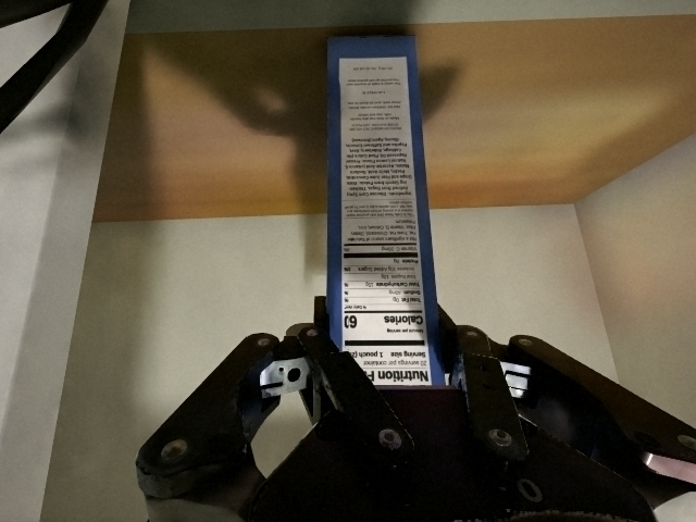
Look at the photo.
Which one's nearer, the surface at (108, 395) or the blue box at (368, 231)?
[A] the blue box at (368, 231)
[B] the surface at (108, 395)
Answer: A
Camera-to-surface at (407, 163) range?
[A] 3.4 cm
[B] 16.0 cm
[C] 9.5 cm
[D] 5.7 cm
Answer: B
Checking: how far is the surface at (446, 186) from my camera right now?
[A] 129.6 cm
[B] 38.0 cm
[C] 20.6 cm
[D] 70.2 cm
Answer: B
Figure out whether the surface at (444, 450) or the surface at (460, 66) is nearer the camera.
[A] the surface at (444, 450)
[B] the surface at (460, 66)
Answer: A
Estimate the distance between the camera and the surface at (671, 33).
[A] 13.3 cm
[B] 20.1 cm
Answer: B
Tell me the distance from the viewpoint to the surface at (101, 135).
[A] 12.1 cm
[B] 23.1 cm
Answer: A
